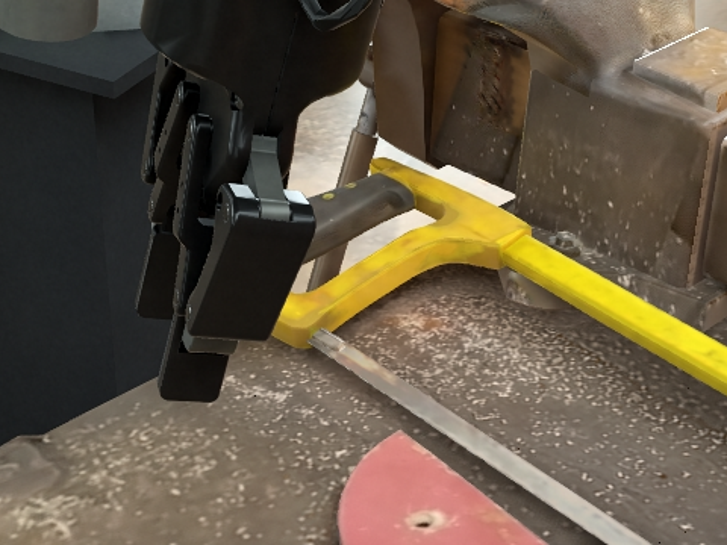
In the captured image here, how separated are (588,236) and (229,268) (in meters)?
0.351

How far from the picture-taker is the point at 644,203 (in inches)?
29.60

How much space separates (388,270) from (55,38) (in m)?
0.356

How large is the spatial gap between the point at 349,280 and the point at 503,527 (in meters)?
0.173

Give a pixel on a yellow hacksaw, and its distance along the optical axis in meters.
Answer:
(496, 246), 0.764 meters

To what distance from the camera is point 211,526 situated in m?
0.639

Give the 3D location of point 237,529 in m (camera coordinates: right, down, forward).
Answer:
(-0.053, 0.107, 0.638)

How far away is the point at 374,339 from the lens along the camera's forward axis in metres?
0.753

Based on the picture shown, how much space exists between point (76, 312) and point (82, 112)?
0.577 feet

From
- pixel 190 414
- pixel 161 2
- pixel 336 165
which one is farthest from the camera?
pixel 336 165

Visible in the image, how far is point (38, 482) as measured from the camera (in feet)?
2.166

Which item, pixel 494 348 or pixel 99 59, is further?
pixel 99 59

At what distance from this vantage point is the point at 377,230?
229.4cm

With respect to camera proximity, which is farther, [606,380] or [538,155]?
[538,155]

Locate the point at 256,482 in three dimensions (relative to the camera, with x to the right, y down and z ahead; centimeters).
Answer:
(-4.6, 9.1, 66.3)

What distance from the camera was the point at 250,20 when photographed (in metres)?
0.463

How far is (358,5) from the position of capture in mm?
426

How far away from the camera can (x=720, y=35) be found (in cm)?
77.0
